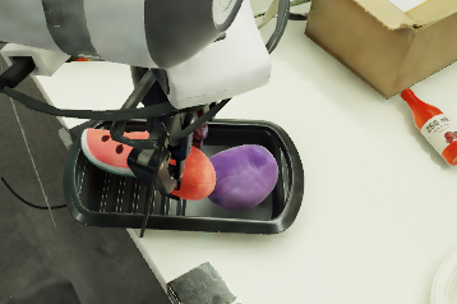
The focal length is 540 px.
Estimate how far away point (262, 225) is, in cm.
53.1
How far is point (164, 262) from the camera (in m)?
0.542
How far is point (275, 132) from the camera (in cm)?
60.8
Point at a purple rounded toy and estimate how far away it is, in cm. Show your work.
Pixel: (248, 185)
Edge pixels: (242, 145), (242, 210)
Apparent size = 210 - 145 = 65 px
Actual size ≈ 6.6 cm
Distance = focal length · actual size / apparent size = 540 · 6.6 / 65 = 54.8 cm
